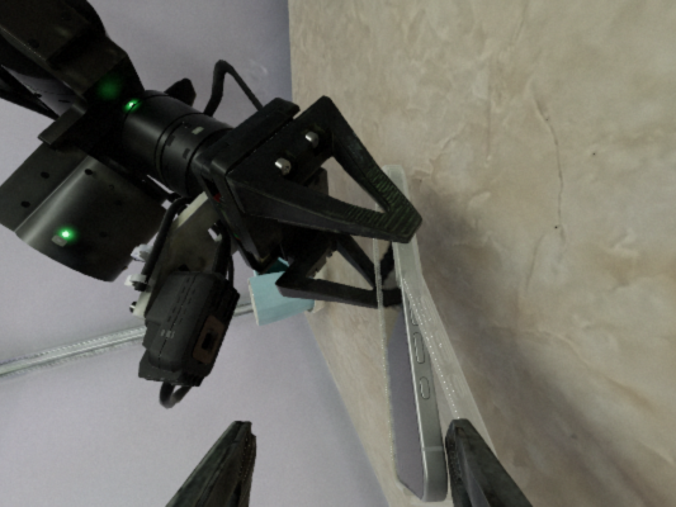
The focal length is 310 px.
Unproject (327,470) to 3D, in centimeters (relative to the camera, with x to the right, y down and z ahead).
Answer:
(-1.5, 37.4, 54.0)

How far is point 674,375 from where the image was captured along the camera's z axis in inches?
4.56

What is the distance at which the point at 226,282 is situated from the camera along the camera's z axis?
16.3 centimetres

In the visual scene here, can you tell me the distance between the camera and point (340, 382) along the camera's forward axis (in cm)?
58.7

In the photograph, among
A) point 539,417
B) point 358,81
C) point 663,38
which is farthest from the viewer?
point 358,81

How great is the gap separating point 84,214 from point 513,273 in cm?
24.9

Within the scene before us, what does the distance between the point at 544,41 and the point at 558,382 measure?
172 millimetres

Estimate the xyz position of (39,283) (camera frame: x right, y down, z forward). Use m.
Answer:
(-0.557, 0.056, 0.624)

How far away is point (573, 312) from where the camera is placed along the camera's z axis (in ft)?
0.488

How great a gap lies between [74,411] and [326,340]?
0.489 meters

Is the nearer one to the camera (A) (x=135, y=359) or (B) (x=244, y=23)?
(B) (x=244, y=23)

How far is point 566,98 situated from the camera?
134 millimetres

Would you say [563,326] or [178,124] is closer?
[563,326]

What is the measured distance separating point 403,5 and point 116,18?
18.10 inches

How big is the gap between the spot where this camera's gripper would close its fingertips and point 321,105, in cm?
14.2

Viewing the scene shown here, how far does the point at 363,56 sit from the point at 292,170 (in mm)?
209

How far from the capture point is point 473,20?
0.172 metres

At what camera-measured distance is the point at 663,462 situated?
0.124 m

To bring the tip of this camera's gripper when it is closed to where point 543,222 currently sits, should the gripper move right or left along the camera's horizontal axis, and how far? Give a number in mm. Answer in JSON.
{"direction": "right", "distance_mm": 102}

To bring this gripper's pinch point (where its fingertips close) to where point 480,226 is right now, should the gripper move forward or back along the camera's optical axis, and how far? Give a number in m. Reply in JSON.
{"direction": "forward", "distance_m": 0.092}

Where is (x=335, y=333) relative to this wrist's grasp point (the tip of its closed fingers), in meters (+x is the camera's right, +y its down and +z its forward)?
(-0.007, 0.082, 0.453)

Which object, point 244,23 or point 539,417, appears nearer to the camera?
point 539,417

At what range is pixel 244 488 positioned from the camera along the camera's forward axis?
96 mm

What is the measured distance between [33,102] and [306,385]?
603 mm

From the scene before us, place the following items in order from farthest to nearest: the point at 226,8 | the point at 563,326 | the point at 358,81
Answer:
the point at 226,8 > the point at 358,81 > the point at 563,326

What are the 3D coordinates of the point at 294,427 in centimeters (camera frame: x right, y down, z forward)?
(-7.9, 33.1, 59.8)

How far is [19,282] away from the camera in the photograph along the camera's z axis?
0.610m
